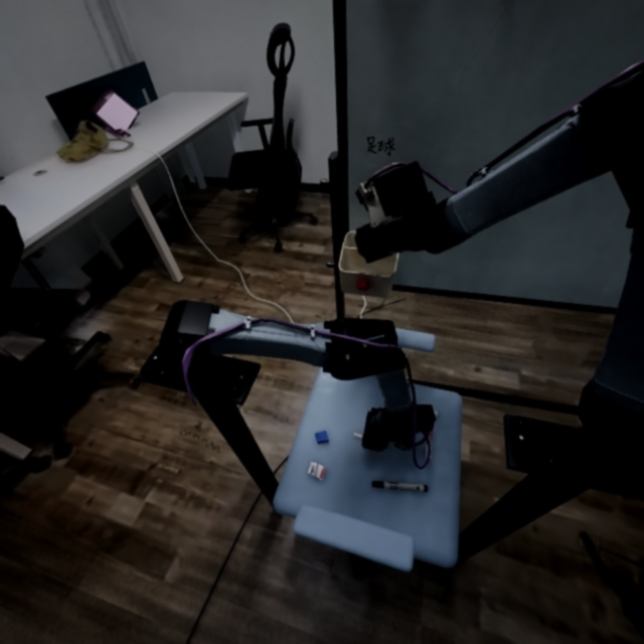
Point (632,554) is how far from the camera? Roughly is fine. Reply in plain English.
Along the camera's viewing axis, point (632,554) is 107 cm out.
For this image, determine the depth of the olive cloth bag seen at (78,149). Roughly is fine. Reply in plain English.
Looking through the camera, the olive cloth bag seen at (78,149) is about 185 cm away.
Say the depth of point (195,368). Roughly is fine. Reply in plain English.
Relative to the camera, point (195,368) sits at a depth of 56 cm.
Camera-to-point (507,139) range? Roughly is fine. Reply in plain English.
Relative to the camera, point (507,139) sits at a depth of 57 cm.
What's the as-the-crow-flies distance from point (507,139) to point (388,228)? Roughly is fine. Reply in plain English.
A straight line from point (507,139) to point (388,228) would be 26 cm long.
